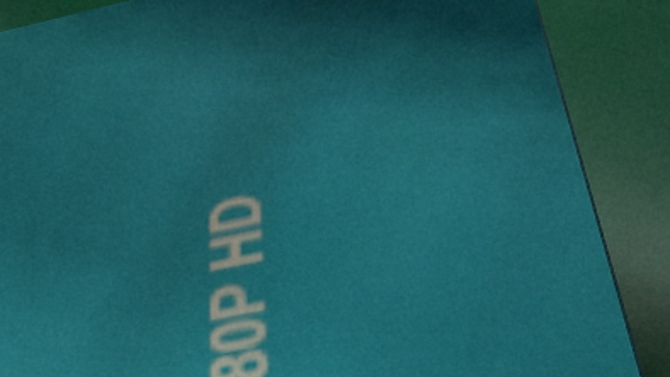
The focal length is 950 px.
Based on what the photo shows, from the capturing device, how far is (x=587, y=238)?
13.5 centimetres

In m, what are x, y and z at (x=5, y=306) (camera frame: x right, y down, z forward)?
(-0.053, 0.019, 0.154)

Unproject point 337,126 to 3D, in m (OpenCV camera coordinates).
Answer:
(0.000, -0.010, 0.157)

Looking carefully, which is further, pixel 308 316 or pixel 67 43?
pixel 67 43

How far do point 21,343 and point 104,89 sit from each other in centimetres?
5.0

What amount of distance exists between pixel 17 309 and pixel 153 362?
27 mm

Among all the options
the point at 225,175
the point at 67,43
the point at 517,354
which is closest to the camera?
the point at 517,354

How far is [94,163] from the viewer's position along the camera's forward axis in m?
0.17

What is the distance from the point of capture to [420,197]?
0.15 m

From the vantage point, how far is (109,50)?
0.18 metres

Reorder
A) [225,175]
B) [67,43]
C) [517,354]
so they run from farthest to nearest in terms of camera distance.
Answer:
1. [67,43]
2. [225,175]
3. [517,354]

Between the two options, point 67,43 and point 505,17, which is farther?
point 67,43

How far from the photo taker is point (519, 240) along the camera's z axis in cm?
13.8

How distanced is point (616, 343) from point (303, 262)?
0.154 feet

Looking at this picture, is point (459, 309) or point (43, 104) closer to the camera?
point (459, 309)

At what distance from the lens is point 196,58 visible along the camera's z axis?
0.569ft

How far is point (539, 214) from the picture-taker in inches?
5.47

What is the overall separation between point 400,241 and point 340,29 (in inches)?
1.79

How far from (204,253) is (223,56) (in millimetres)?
41

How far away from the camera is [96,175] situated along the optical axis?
164 mm

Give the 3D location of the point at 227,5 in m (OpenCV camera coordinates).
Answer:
(-0.020, -0.034, 0.179)

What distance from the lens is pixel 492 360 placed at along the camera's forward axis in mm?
129

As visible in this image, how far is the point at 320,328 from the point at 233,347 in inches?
0.52
